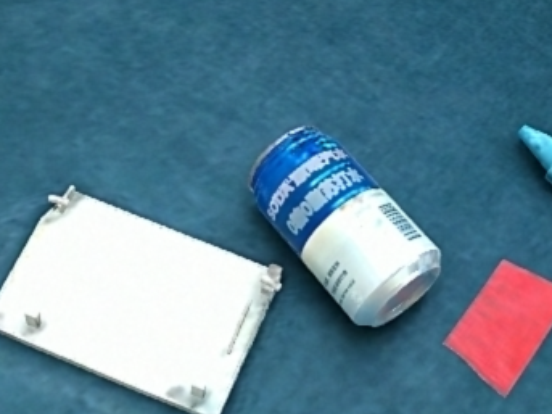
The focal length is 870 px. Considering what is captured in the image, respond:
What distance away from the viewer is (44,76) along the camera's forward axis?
23.67 inches

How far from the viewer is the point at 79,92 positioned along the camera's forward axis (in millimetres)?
597

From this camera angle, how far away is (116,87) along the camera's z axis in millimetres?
603

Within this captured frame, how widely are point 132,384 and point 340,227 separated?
0.146 m

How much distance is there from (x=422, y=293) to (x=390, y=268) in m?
0.055

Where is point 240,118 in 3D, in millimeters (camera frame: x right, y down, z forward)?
(-25, -61, 602)

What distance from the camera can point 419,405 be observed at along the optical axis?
1.643 ft

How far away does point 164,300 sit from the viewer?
1.674 ft

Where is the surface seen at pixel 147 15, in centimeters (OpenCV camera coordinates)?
(-9.6, -14.3, 64.5)

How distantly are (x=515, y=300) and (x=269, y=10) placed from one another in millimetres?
284

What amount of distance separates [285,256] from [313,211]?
0.057 m

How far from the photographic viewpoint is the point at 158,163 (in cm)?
57.2

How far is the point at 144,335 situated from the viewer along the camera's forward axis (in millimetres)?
496

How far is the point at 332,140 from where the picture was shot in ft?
1.722

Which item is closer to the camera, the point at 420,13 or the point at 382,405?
the point at 382,405
